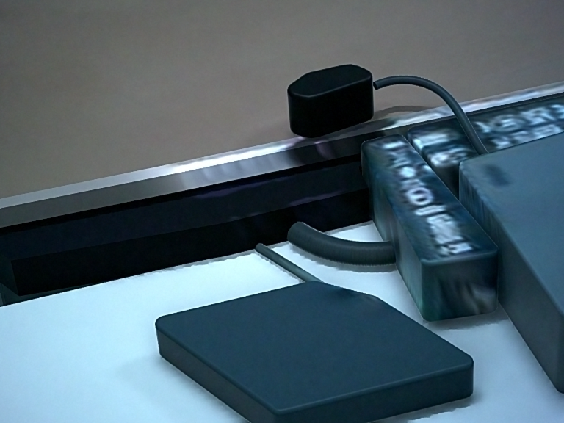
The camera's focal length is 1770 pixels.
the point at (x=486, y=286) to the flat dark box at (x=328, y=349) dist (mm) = 69
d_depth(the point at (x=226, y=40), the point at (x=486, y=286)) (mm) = 106
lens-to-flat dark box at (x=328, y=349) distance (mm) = 654
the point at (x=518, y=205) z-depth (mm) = 670
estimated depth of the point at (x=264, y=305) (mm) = 674
